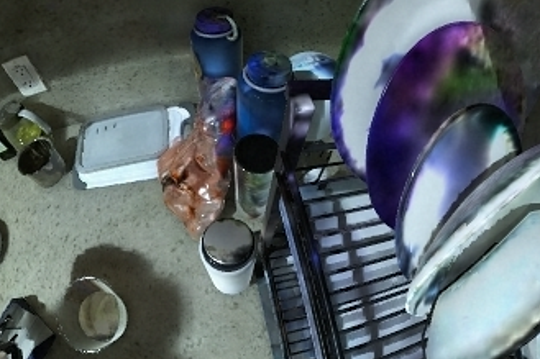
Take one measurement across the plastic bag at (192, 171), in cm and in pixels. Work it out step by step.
Physical span ≈ 28.6 cm
Edge pixels: (184, 225), (207, 77)
Span in the image = √((207 - 184)² + (225 - 77)²) = 150 px
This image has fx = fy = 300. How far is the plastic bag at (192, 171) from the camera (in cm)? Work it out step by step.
Distance from the camera = focal length · physical span / span in the image = 300 · 28.6 / 150 = 57.2 cm
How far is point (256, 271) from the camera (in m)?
0.547
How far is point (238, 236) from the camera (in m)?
0.345
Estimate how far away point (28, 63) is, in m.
0.465
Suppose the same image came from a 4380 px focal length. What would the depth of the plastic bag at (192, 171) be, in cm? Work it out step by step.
Distance from the camera = focal length · physical span / span in the image = 4380 · 28.6 / 150 = 835.1 cm
